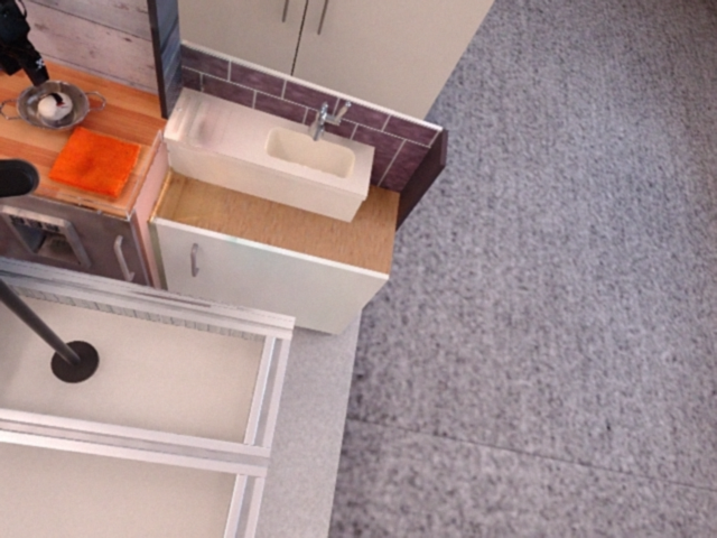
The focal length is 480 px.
Query: Which sits further from the lens, the spot at 241,9 or the orange cloth @ 86,152? Tell me briefly.
Result: I'd go with the spot at 241,9.
Query: camera to the spot at 574,405 distance pls
Tell me briefly.
Result: 150.4 centimetres, roughly.
Query: Of the spot at 499,140 and the spot at 210,500, which one is farther from the camera? Tell me briefly.
Result: The spot at 499,140 sits farther back.
Query: What depth does the camera see the spot at 55,362 at? Tell me briefly.
Result: Around 67.6 centimetres.
